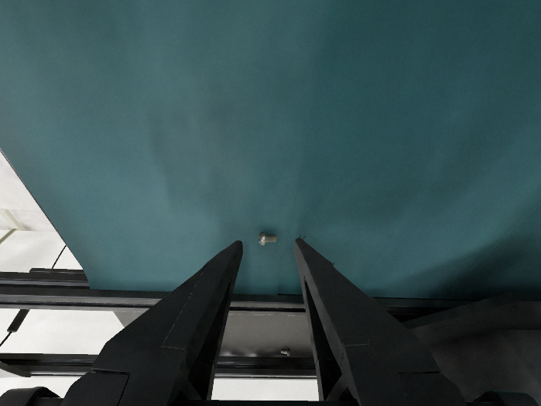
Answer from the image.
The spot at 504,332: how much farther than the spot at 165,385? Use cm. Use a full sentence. The additional distance from the camera to the spot at 504,332, beyond the spot at 165,385, is 10.0 cm.
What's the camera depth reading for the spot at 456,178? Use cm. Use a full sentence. The estimated depth of the spot at 456,178 from the camera is 12.7 cm.
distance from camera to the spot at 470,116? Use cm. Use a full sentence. In camera coordinates, the spot at 470,116 has a depth of 10.7 cm.
